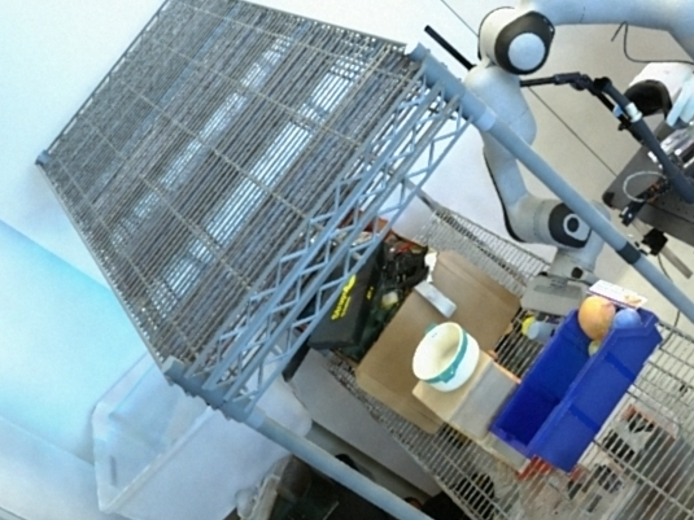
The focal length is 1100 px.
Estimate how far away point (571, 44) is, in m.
3.15
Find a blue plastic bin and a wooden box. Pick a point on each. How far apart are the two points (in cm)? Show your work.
Blue plastic bin: at (553, 431), depth ≈ 201.6 cm
Wooden box: at (476, 415), depth ≈ 210.3 cm
Difference across the image ≈ 13.8 cm
Depth difference = 210.3 - 201.6 = 8.7 cm
Distance = √(difference across the image² + depth difference²) = √(13.8² + 8.7²) = 16.3 cm
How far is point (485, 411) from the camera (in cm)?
211.0
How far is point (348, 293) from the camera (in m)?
2.49
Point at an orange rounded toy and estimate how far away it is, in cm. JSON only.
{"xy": [602, 310], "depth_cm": 207.7}
